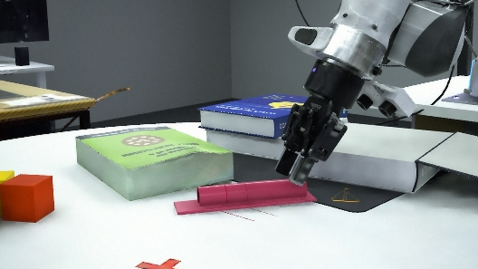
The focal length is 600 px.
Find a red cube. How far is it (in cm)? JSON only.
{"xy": [20, 196], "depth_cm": 77.1}
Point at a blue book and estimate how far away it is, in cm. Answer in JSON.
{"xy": [264, 108], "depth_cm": 113.8}
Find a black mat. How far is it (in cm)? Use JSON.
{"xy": [365, 198], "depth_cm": 83.7}
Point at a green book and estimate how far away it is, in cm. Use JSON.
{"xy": [174, 156], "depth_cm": 88.4}
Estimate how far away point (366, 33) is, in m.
0.80
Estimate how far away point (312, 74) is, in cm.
82.9
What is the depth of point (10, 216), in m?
0.78
